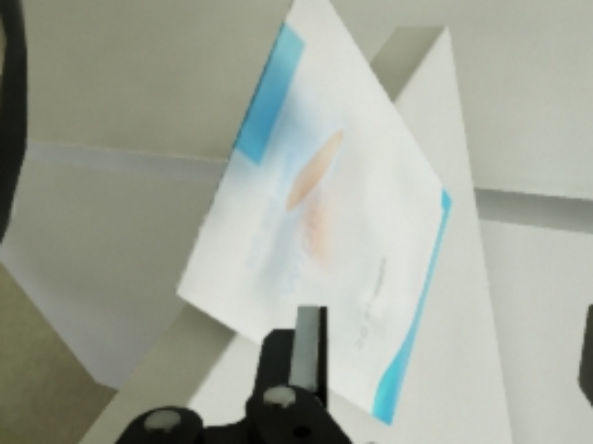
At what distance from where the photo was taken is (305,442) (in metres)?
0.107

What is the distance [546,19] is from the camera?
426mm

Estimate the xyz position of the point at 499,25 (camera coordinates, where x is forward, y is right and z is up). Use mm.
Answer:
(442, 128, 123)

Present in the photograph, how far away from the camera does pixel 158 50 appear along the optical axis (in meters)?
0.597

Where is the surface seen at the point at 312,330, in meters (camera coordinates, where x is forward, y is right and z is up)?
(0.147, 0.004, -0.022)

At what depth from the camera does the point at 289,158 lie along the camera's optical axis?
24.9 cm

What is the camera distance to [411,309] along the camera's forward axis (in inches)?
14.19

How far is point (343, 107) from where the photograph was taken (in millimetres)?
272

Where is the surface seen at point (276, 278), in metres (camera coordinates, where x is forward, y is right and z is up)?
(0.251, -0.007, -0.020)

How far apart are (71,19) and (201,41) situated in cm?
15.0

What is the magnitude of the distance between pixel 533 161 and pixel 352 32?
6.07 inches

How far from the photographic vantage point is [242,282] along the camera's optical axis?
0.237m

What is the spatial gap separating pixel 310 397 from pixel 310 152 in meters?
0.147

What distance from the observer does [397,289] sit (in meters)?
0.338

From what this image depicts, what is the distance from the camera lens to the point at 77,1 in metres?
0.638
